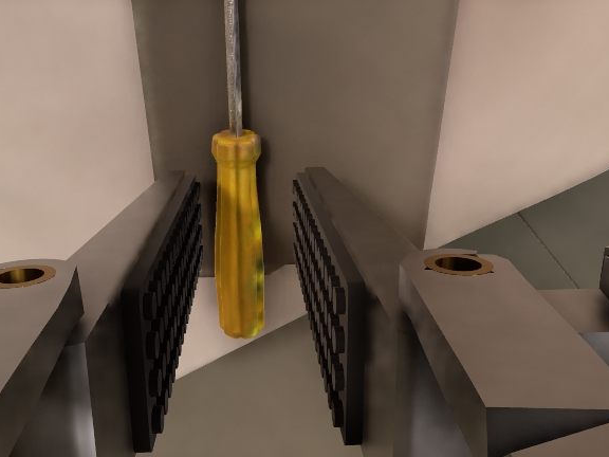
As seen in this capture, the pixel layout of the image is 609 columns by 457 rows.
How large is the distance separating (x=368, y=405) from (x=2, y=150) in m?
0.12

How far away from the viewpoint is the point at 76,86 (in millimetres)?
140

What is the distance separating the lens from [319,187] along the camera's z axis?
11.3 centimetres

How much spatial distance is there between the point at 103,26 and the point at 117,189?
0.135ft

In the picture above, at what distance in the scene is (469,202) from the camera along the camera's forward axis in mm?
166

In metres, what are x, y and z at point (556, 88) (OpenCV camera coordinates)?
(0.061, -0.034, 0.152)

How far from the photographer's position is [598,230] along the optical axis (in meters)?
0.54

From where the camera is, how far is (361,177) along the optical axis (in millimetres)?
157

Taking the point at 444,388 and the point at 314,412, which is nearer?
the point at 444,388

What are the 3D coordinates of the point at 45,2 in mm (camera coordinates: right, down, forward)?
(-57, -50, 130)

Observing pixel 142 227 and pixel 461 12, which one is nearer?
pixel 142 227

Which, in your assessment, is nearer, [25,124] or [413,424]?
[413,424]

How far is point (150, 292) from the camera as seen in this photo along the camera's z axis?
6.7 cm

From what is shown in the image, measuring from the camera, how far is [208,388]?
0.26 m

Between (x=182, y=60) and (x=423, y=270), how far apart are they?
0.10 m

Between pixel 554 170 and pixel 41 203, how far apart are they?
5.31 inches

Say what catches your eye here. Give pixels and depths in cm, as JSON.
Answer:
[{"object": "yellow screwdriver", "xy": [234, 297], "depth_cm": 15.7}]

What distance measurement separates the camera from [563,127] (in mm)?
158
